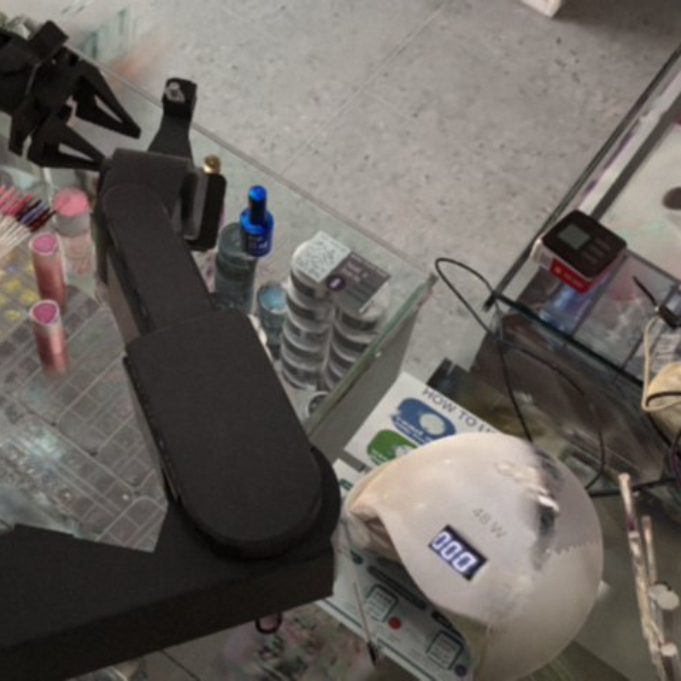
the card reader box at <573, 236> measured width: 2.9 inches
camera range to the white uv nail lamp at <507, 561>: 33.0 inches
3D dist the white uv nail lamp at <507, 561> to the card reader box at <573, 236>: 15.5 inches
